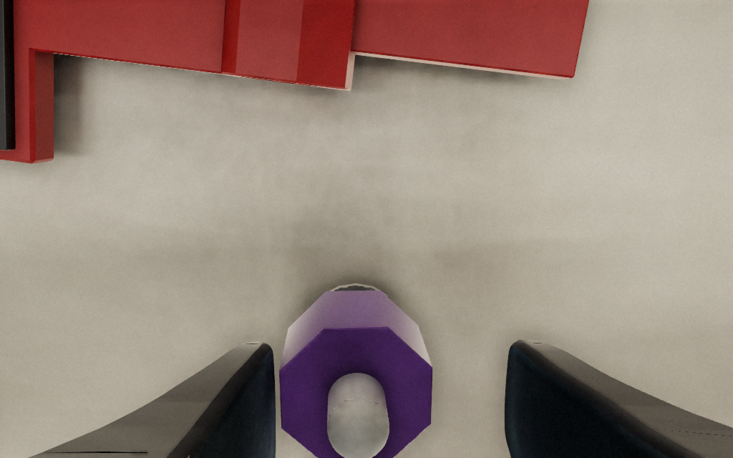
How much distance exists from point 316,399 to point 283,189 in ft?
0.136

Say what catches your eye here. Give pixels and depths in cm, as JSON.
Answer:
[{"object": "purple cylinder", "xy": [379, 379], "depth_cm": 8.9}]

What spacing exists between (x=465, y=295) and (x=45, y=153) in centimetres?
8.2

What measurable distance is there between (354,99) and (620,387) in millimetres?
66

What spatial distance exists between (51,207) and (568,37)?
0.319 ft

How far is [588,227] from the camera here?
0.115 metres

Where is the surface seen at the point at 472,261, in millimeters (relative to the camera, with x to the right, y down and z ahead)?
(22, 7, 116)

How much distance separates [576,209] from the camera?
114 mm

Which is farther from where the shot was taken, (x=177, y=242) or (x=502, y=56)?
(x=177, y=242)

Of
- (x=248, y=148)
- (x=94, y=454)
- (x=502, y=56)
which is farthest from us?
(x=248, y=148)

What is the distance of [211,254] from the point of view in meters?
0.113

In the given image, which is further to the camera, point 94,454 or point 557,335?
point 557,335

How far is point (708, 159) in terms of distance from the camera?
0.371 ft

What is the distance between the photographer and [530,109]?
0.358 feet

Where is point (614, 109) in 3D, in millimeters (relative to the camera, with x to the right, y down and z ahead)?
(48, -23, 110)

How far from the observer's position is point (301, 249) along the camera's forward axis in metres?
0.113

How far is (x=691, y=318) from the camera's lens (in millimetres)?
121

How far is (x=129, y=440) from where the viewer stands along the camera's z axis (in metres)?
0.058
